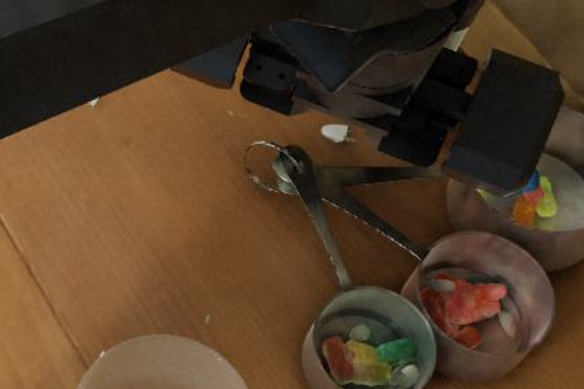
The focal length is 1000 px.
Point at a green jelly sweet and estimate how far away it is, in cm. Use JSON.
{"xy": [388, 352], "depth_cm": 50.3}
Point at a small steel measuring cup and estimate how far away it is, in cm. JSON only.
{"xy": [363, 304], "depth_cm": 51.5}
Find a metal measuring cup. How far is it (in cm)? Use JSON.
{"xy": [528, 311], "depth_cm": 52.8}
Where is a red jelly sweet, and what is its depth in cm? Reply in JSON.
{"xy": [458, 312], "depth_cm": 50.6}
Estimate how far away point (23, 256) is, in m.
0.526
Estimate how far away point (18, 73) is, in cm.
23.4
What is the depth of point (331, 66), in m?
0.362
